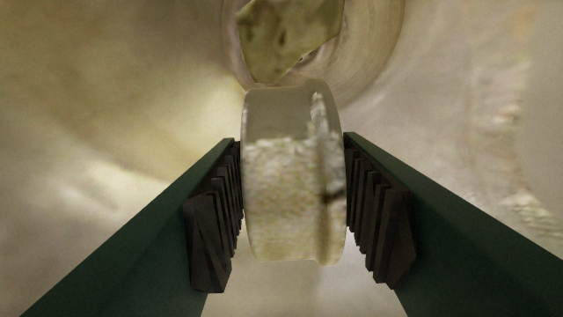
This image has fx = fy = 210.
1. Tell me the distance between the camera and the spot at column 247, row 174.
I'd estimate 6.7 centimetres.
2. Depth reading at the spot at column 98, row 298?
Estimated at 2.1 centimetres.
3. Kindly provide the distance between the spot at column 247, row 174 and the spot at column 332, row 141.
I get 2.9 centimetres.
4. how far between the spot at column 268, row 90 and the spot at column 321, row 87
My estimate is 2.2 centimetres.
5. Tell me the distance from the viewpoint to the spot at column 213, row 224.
The depth is 4.1 centimetres.
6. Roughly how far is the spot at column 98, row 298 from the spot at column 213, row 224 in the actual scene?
It's about 2.1 centimetres.
